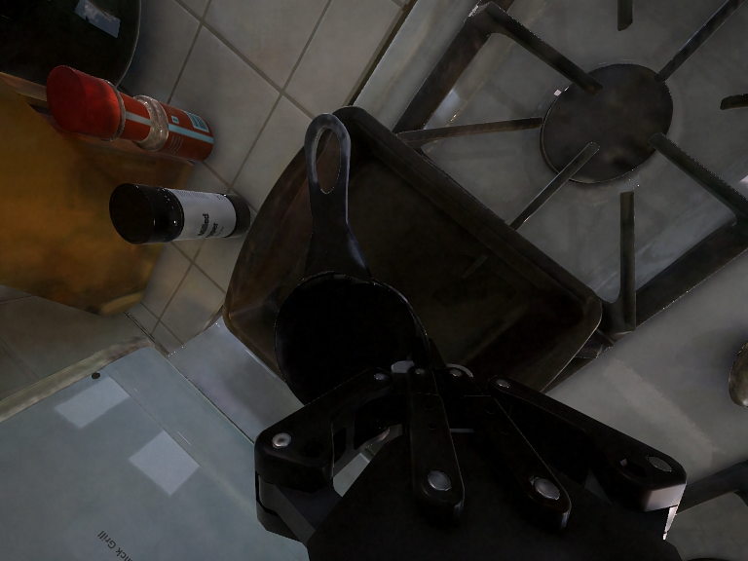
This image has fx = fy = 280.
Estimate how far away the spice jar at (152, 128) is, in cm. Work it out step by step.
True span: about 4.4 cm
Endpoints: (148, 150), (159, 101)
Span in pixels = sqrt((159 - 148)^2 + (150 - 101)^2) = 50 px
Depth = focal length * true span / span in pixels = 280 * 4.4 / 50 = 24.6 cm
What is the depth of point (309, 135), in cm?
14.1
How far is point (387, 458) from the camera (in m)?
0.08
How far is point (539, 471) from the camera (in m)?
0.07
